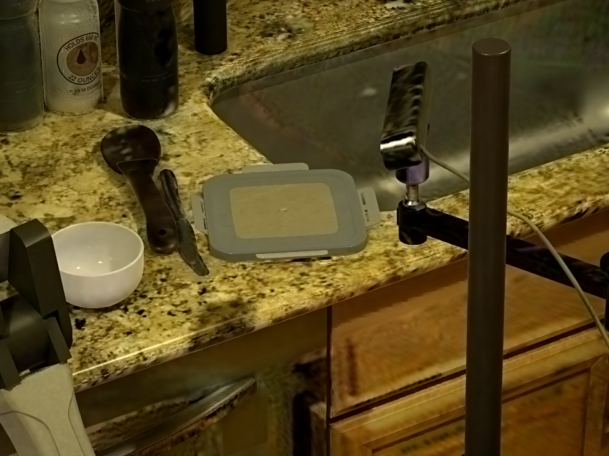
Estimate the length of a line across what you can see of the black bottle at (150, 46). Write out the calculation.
Actual span: about 7.2 cm
Edge pixels: (117, 48), (177, 46)
Span in pixels = sqrt((177 - 117)^2 + (48 - 46)^2) = 60 px
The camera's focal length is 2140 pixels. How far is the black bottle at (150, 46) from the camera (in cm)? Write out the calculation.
Depth = focal length * actual span / span in pixels = 2140 * 7.2 / 60 = 256.8 cm
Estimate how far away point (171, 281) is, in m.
2.310
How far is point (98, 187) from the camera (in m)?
2.484
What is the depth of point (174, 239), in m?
2.358
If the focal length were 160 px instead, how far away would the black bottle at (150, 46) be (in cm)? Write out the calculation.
Depth = focal length * actual span / span in pixels = 160 * 7.2 / 60 = 19.2 cm
